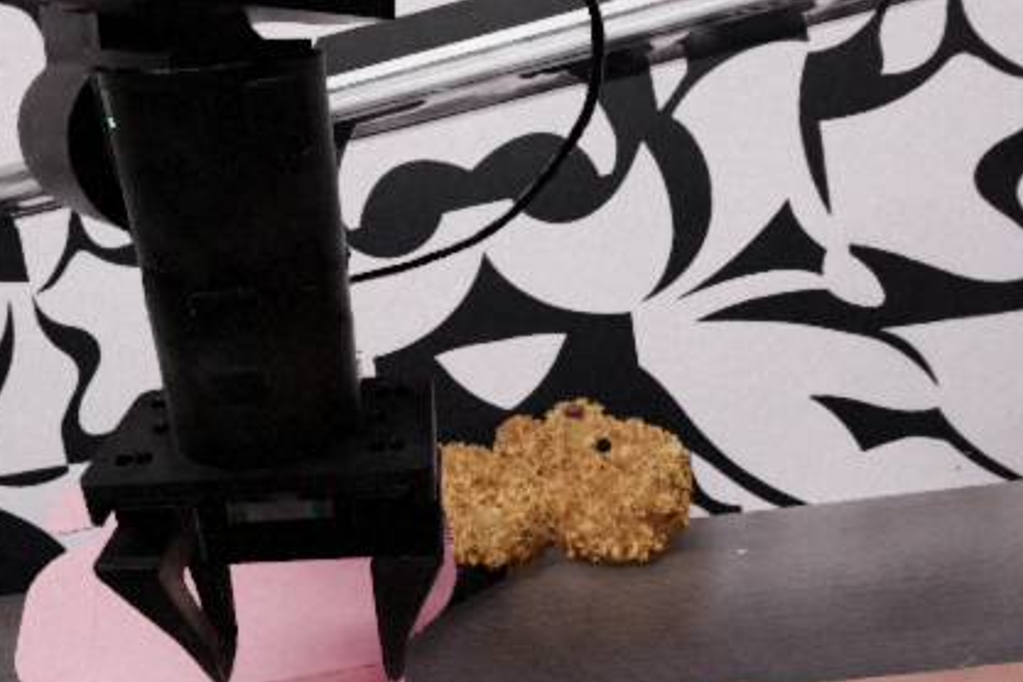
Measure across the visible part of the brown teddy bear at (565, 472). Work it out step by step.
Actual size ≈ 11.6 cm
Opposite edges: (561, 402), (571, 556)
Size in pixels = √((571 − 561)² + (556 − 402)²) = 154 px
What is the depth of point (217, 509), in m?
0.244
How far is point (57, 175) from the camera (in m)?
0.258
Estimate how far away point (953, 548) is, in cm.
51.6
